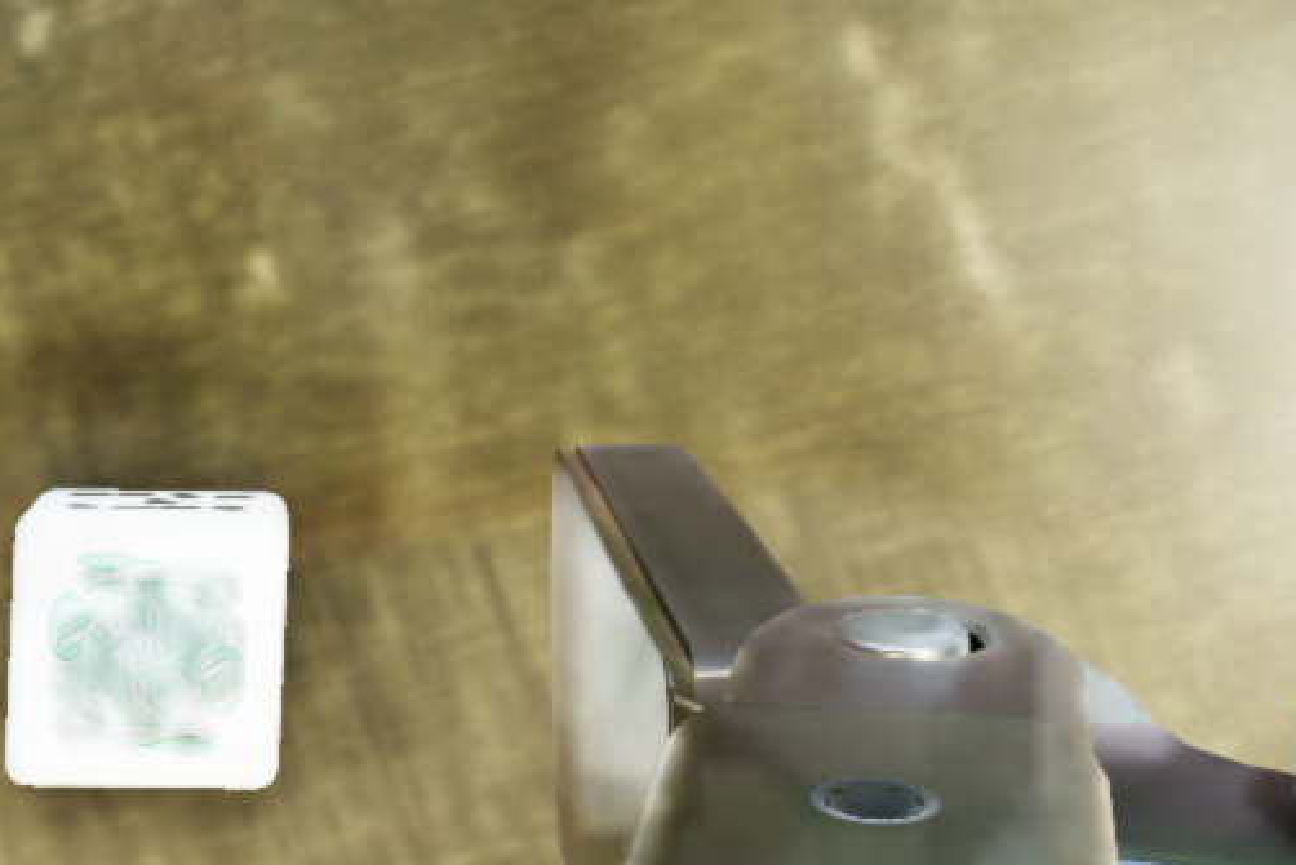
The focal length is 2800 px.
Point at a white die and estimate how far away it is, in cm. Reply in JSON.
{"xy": [112, 680], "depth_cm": 16.2}
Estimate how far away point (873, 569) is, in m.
0.179
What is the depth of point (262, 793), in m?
0.179
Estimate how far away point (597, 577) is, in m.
0.125
